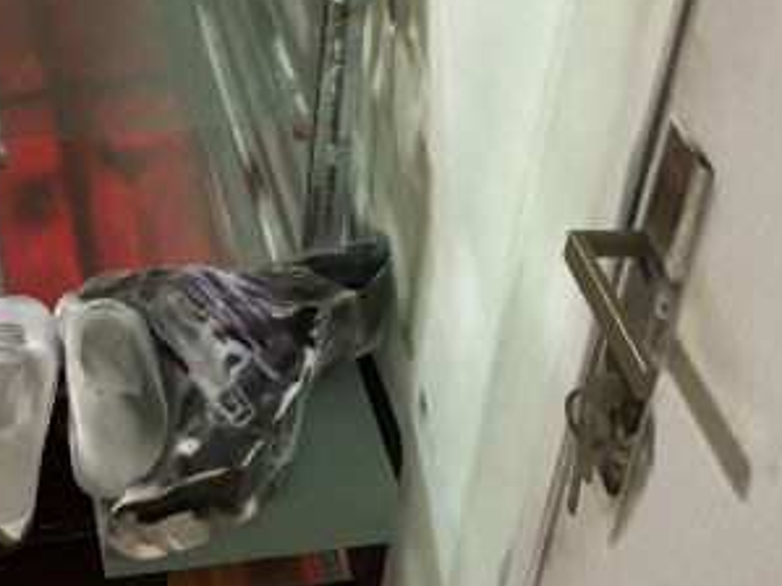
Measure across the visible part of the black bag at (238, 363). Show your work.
True size ≈ 24.5 cm
Endpoints: (215, 264), (271, 499)
Size in the image = sqrt((271 - 215)^2 + (499 - 264)^2) = 242 px
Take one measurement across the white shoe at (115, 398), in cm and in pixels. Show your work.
True size ≈ 9.3 cm
Endpoints: (68, 401), (164, 396)
Size in the image = sqrt((164 - 68)^2 + (401 - 396)^2) = 96 px
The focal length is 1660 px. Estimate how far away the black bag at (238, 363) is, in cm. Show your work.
Distance = focal length * true size / size in the image = 1660 * 24.5 / 242 = 168.1 cm
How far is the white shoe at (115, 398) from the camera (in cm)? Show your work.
Distance = focal length * true size / size in the image = 1660 * 9.3 / 96 = 160.8 cm
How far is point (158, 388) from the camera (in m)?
1.606
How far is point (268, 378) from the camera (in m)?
1.600
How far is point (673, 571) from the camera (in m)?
1.110
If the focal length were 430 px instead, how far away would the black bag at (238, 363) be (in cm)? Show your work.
Distance = focal length * true size / size in the image = 430 * 24.5 / 242 = 43.5 cm
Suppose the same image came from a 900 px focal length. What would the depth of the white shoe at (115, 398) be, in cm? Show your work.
Distance = focal length * true size / size in the image = 900 * 9.3 / 96 = 87.2 cm
